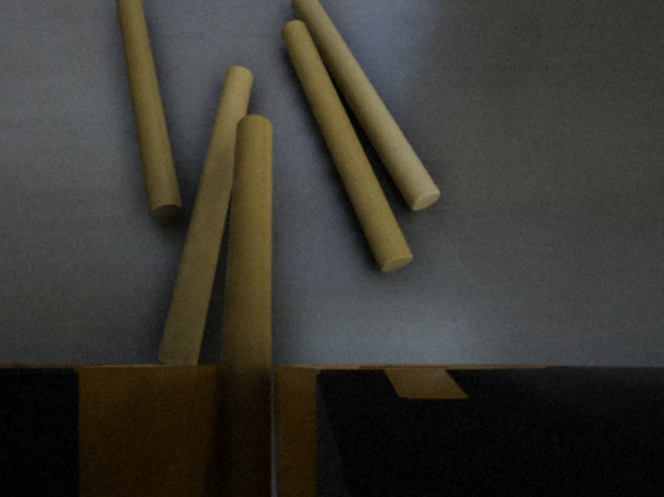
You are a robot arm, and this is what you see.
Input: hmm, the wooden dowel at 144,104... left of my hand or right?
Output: Left
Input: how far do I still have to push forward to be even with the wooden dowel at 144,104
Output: 6 cm
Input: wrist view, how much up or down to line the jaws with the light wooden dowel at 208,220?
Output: Up by 3 cm
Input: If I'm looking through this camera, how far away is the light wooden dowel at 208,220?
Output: 13 cm
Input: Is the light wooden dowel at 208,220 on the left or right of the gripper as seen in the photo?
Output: Left
